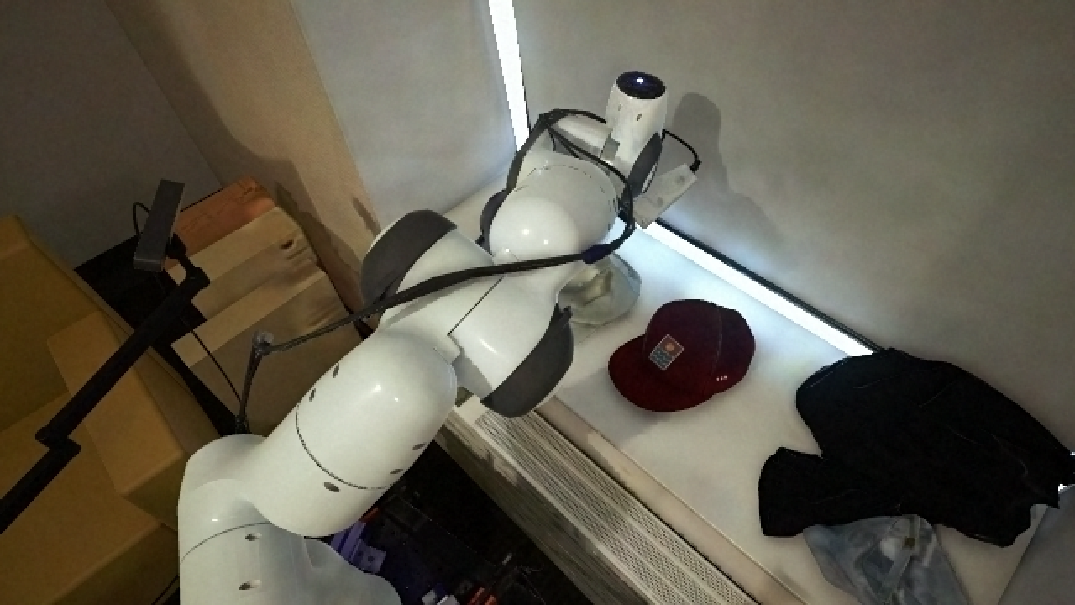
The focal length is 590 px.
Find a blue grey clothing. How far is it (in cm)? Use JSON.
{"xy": [875, 560], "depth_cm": 85.0}
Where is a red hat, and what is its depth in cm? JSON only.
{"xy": [660, 357], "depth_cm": 105.0}
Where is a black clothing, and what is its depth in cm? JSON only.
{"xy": [966, 459], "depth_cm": 84.1}
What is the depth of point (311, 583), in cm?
56.3
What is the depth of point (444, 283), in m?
0.487
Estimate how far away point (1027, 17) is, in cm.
60.2
